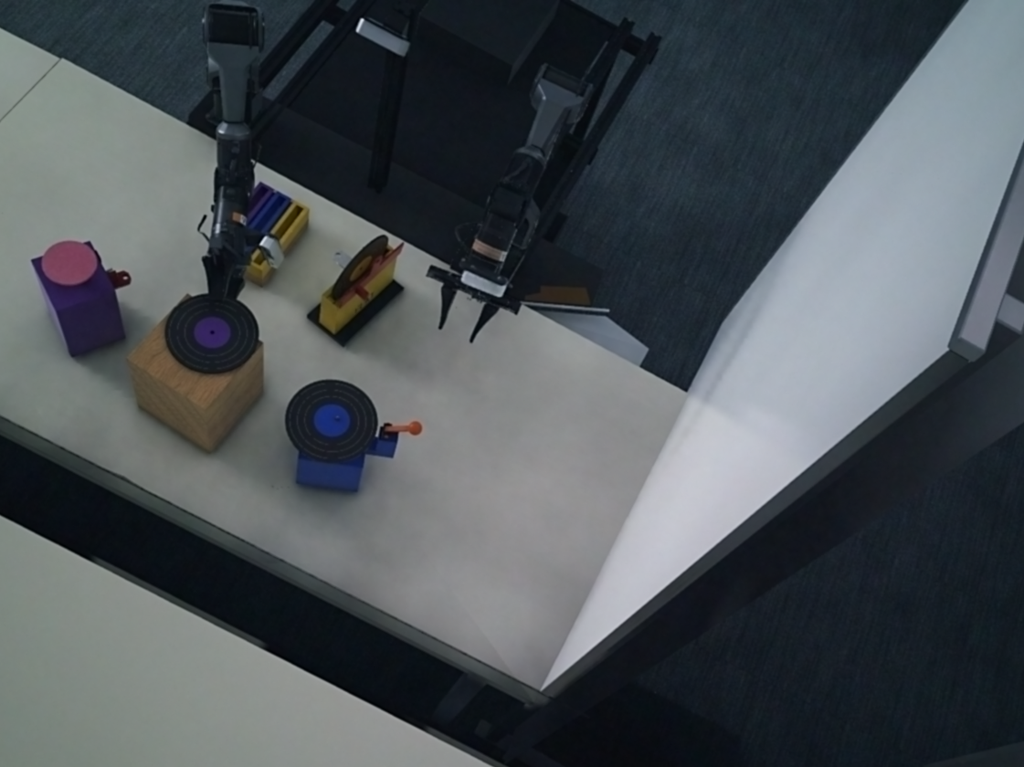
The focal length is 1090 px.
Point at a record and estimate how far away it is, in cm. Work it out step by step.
Pixel: (198, 309)
Endpoints: (165, 329), (258, 338)
Apparent size = √((258 - 165)² + (338 - 329)²) = 93 px
Real size ≈ 14.9 cm
Distance = focal length × real size / apparent size = 1090 × 14.9 / 93 = 174.6 cm
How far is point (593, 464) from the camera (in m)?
2.07
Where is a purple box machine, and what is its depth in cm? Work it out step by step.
Pixel: (68, 268)
Endpoints: (47, 306), (130, 276)
Apparent size = √((130 - 47)² + (306 - 276)²) = 88 px
Real size ≈ 14.6 cm
Distance = focal length × real size / apparent size = 1090 × 14.6 / 88 = 180.8 cm
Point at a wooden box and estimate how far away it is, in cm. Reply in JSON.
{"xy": [184, 394], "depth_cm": 174.8}
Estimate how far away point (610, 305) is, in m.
3.13
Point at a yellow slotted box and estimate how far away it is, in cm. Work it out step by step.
Pixel: (343, 325)
Endpoints: (323, 330), (396, 261)
Apparent size = √((396 - 323)² + (330 - 261)²) = 100 px
Real size ≈ 19.0 cm
Distance = focal length × real size / apparent size = 1090 × 19.0 / 100 = 207.1 cm
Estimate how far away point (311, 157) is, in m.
2.21
